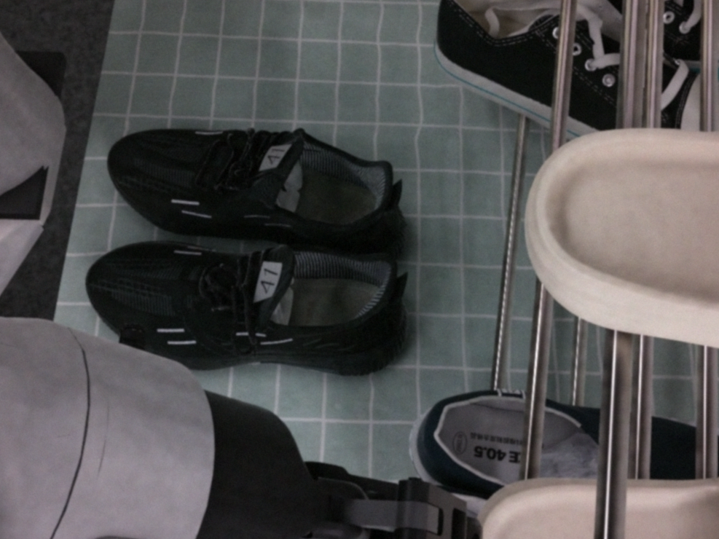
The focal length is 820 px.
Operator: Tell me the distance from the camera to the metal shoe rack near column 613, row 382. In mm, please.
Robot: approximately 330 mm
Operator: Tell me the distance from the camera to the surface at column 608, row 363. In mm, please.
Robot: approximately 335 mm
Operator: Tell me the distance from the camera to the black shoe near column 300, row 194. In mm, please.
Robot: approximately 727 mm
Operator: Tell me the distance from the camera to the surface at column 430, row 331. In mm, please.
Robot: approximately 715 mm
Operator: Tell me the distance from the camera to the surface at column 394, row 131. In mm, please.
Robot: approximately 783 mm
